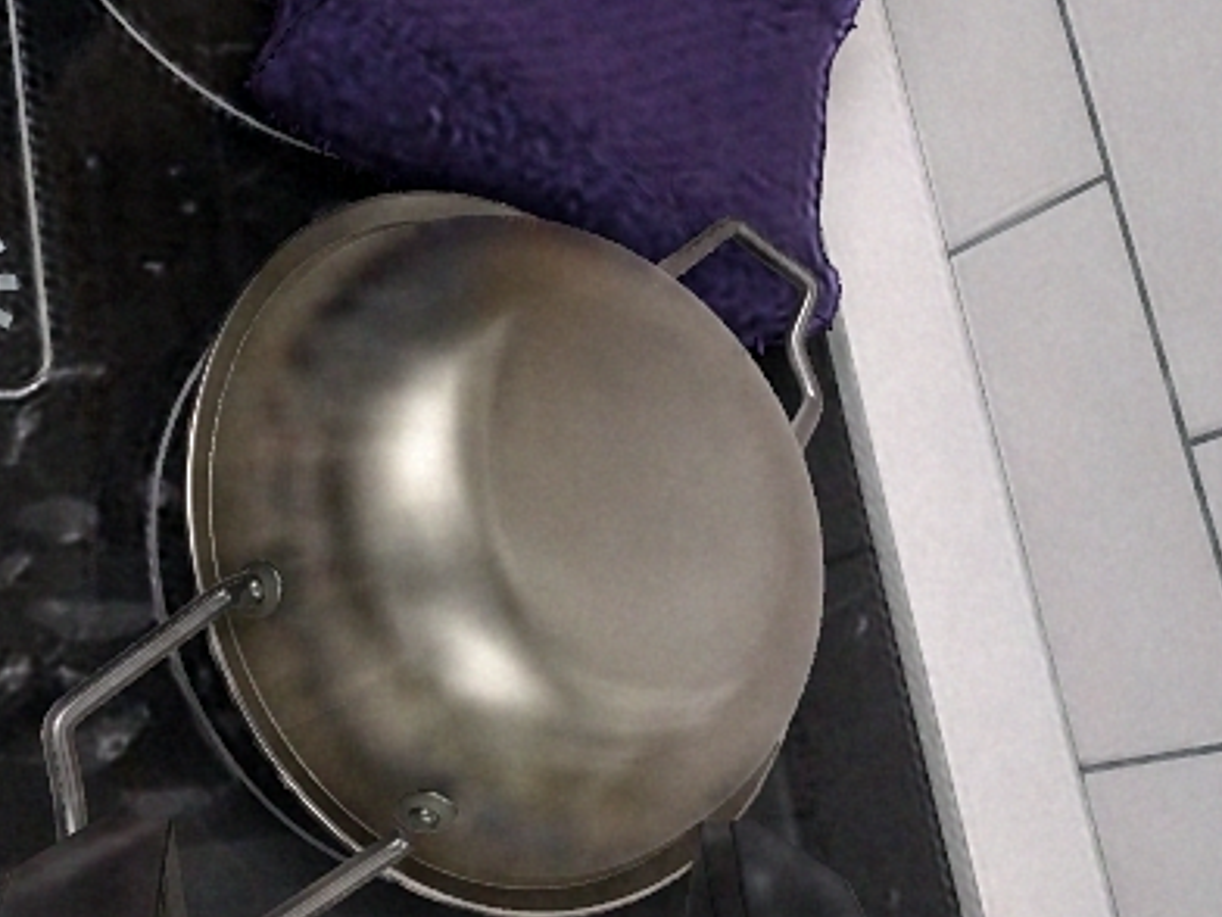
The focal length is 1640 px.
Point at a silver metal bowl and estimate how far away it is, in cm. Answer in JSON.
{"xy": [512, 587], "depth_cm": 18.4}
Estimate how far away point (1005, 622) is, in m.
0.29
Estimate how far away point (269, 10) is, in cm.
24.3
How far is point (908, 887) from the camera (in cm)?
25.7
